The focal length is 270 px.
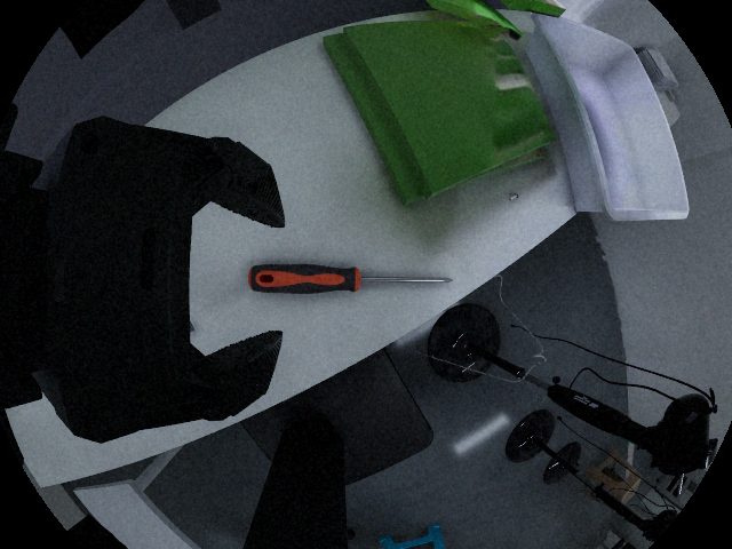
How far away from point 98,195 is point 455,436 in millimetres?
1573

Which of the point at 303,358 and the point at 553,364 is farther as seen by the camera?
the point at 553,364

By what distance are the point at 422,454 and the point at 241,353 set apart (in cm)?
145.3

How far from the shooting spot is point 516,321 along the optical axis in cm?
124.9

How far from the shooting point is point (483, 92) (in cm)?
23.4

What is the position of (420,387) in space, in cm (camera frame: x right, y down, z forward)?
(25.9, 53.7, 120.3)

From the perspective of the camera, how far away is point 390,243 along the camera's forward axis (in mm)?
265

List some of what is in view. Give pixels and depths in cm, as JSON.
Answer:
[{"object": "black stand fan", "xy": [477, 348], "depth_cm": 108.6}, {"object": "white plastic tub", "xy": [594, 76], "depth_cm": 26.9}, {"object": "blue plastic stool", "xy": [388, 541], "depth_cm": 114.1}, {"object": "green boxes", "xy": [406, 98], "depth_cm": 22.6}]

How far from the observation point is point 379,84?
0.733 feet

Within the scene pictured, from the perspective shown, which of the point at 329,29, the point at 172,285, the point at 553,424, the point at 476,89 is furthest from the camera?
the point at 553,424

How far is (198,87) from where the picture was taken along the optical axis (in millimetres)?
244

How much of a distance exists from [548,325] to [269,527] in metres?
1.543

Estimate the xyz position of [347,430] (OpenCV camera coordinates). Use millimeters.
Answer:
(-67, 556, 857)

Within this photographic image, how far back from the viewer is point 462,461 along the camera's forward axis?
4.027 ft

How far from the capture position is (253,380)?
13.1cm

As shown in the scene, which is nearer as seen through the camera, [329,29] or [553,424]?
[329,29]

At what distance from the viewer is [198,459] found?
3.598 ft

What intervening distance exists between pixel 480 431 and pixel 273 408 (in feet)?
3.649
